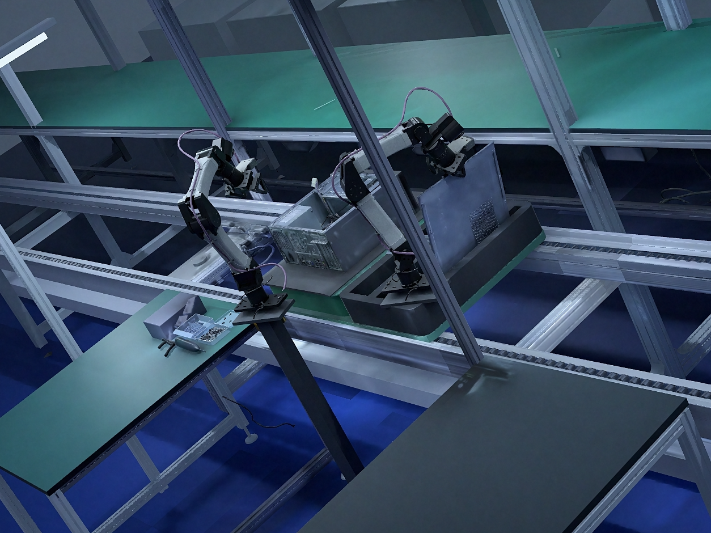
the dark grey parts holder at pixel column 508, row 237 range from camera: 4.13 m
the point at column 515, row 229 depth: 4.15 m
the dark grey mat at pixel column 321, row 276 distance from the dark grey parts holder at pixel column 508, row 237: 0.67 m
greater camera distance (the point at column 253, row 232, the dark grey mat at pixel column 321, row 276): The point at column 253, row 232
